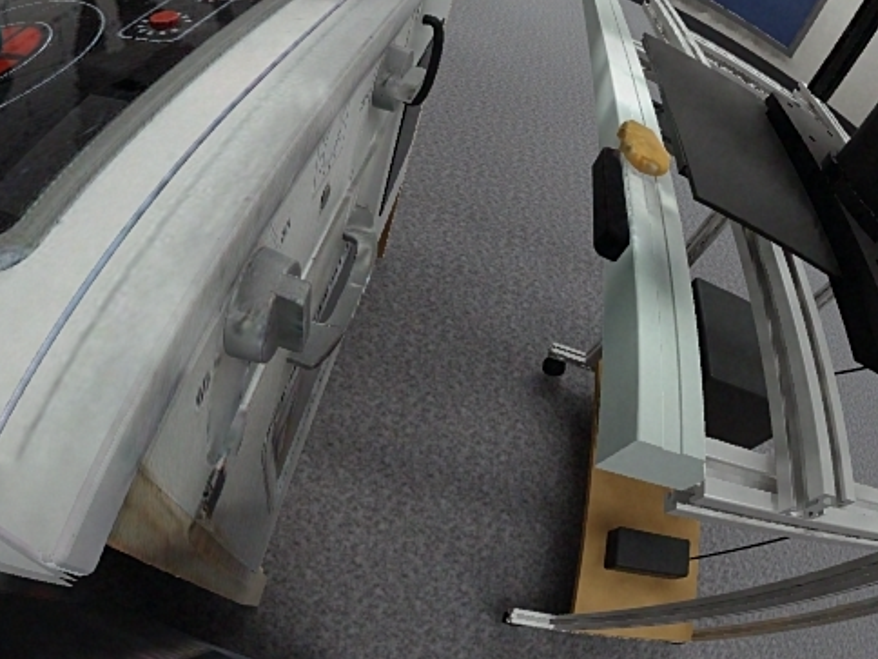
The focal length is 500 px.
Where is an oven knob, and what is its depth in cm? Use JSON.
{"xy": [260, 320], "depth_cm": 15.7}
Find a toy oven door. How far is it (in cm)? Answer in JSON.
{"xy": [282, 402], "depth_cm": 28.8}
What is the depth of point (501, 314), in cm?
93.9
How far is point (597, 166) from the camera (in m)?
0.167
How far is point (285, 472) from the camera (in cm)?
42.6
